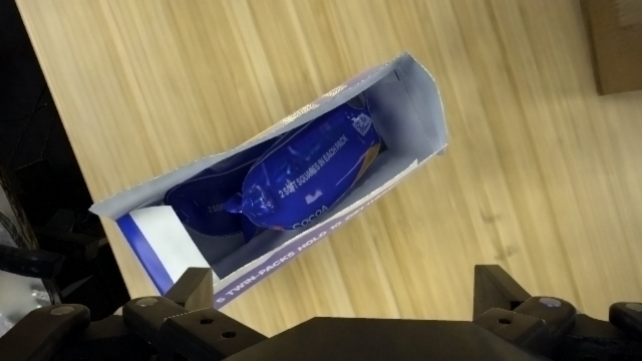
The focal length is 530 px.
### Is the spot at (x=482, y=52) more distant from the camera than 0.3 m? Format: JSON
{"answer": true}

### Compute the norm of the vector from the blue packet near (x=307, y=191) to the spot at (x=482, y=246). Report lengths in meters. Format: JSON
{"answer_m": 0.188}

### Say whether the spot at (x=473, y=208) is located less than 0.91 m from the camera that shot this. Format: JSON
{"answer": true}

